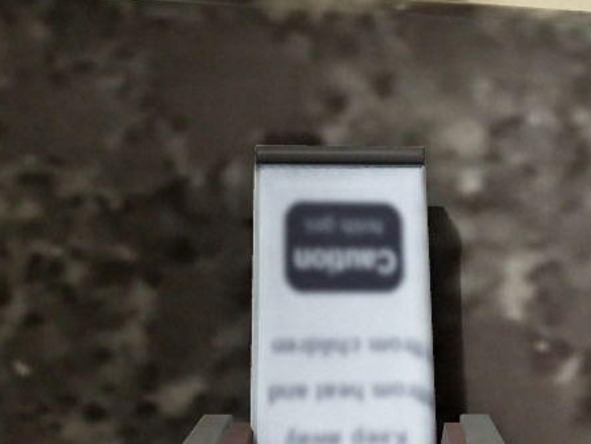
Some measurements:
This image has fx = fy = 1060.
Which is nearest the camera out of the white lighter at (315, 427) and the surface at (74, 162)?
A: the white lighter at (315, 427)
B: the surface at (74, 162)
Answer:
A: the white lighter at (315, 427)
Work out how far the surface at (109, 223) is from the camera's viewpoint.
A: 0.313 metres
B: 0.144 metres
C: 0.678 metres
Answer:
B: 0.144 metres
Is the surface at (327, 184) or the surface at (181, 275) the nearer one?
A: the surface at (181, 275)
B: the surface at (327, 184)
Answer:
B: the surface at (327, 184)
